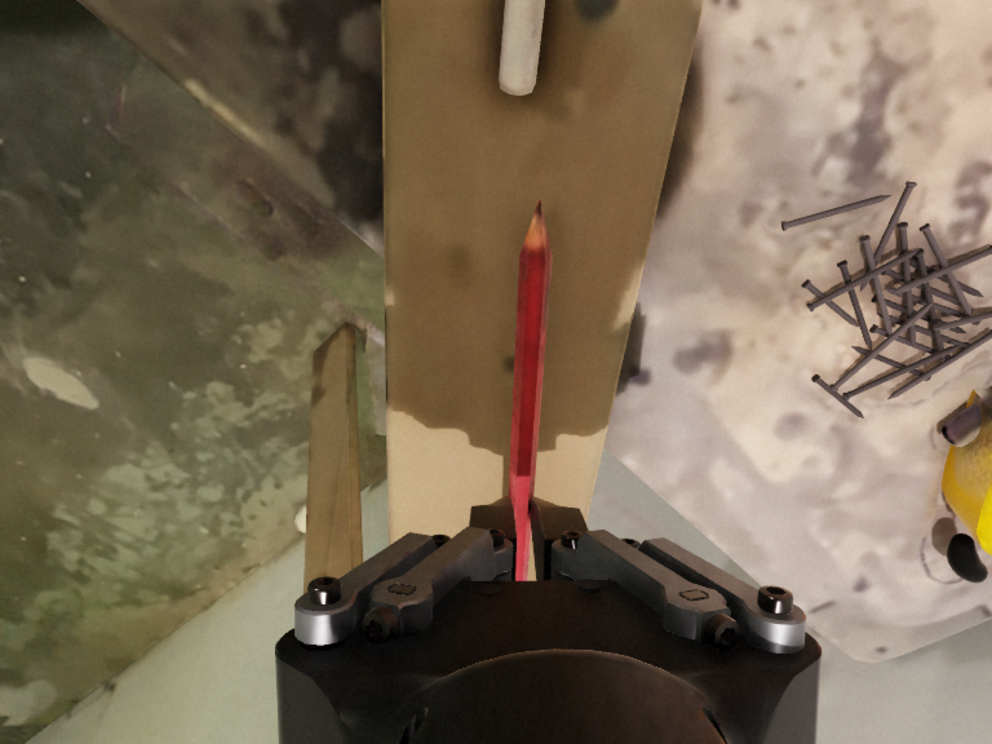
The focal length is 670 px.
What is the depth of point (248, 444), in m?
1.158
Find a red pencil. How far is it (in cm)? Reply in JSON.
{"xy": [535, 277], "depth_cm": 17.4}
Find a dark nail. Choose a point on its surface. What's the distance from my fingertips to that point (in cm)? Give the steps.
Where the fingertips would meet: pixel (519, 502), depth ≈ 23.1 cm
Dark nail: pixel (915, 317), depth ≈ 23.6 cm
Forward = object depth − fingertip depth = 23.6 − 23.1 = 0.5 cm
Right of the fingertips ≈ 13.9 cm
Down from the fingertips ≈ -6.4 cm
Straight-line distance = √(forward² + right² + down²) = √(0.5² + 13.9² + (-6.4)²) = 15.3 cm
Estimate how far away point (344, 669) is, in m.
0.106
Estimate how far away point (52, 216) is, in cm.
93.3
